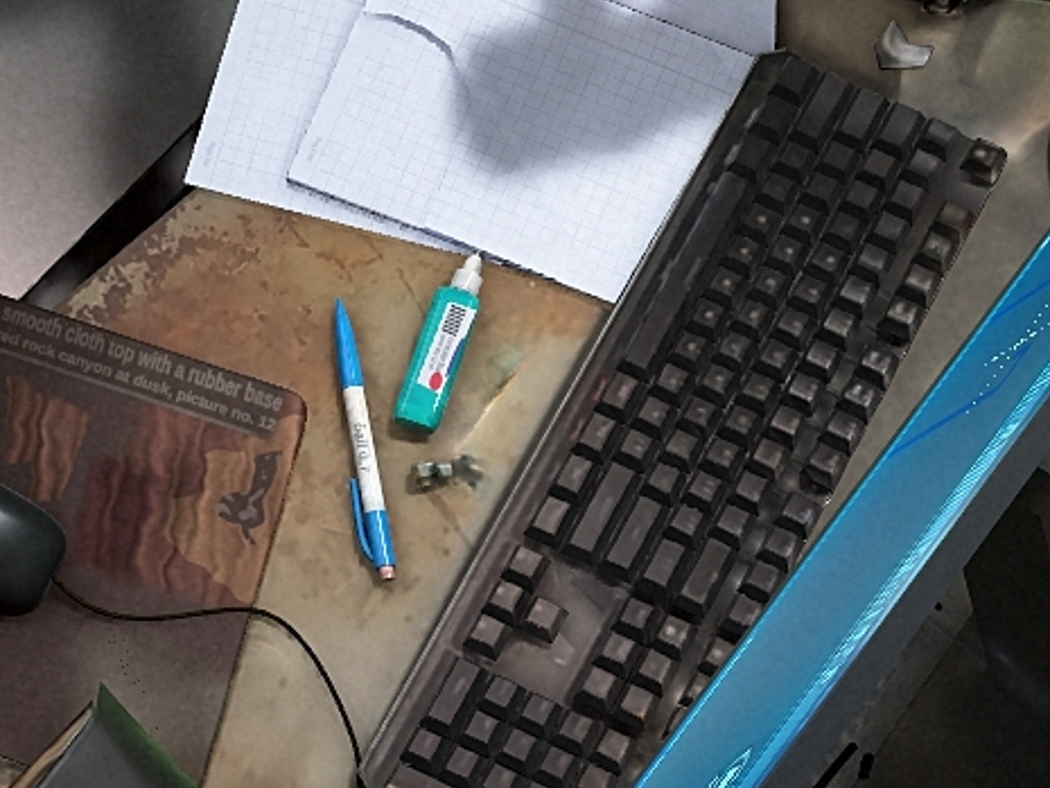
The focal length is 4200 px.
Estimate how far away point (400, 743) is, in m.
1.96
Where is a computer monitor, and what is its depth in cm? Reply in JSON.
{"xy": [1037, 671], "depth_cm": 195.4}
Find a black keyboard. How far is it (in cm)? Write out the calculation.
Location: (832, 278)
Opposite edges: (562, 402), (808, 539)
Size in the image = √((808 − 562)² + (539 − 402)²) = 282 px
True size ≈ 13.8 cm
Depth = focal length × true size ÷ size in the image = 4200 × 13.8 ÷ 282 = 205.5 cm
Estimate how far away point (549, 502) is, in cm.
200.4
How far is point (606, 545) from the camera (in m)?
2.01
